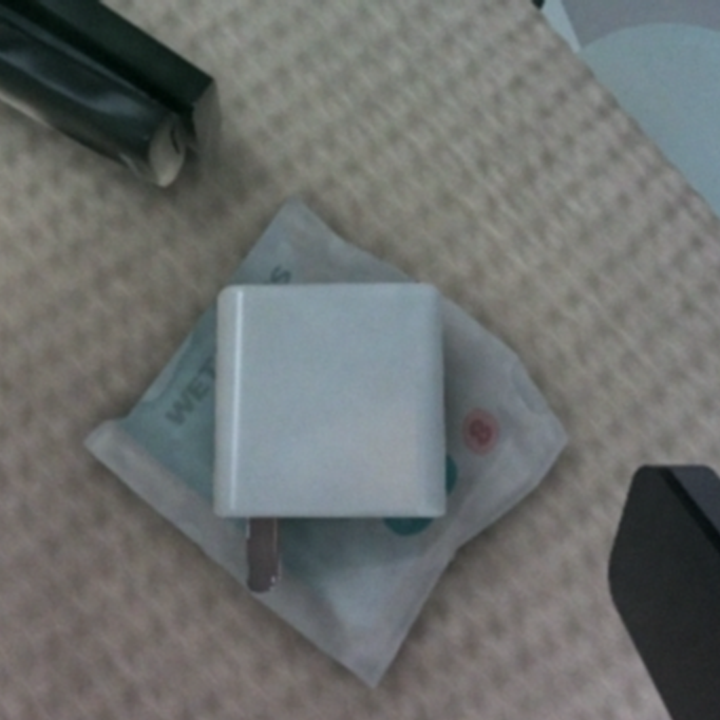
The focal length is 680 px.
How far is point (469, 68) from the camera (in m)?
0.201
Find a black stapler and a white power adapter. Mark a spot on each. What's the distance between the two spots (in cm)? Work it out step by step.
Black stapler: at (47, 49), depth ≈ 16.4 cm
White power adapter: at (332, 406), depth ≈ 14.6 cm
Difference in the image plane ≈ 11.1 cm
Depth difference = 16.4 - 14.6 = 1.8 cm
Total distance = √(difference in the image plane² + depth difference²) = √(11.1² + 1.8²) = 11.2 cm
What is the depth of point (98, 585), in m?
0.182
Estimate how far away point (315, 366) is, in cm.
14.7
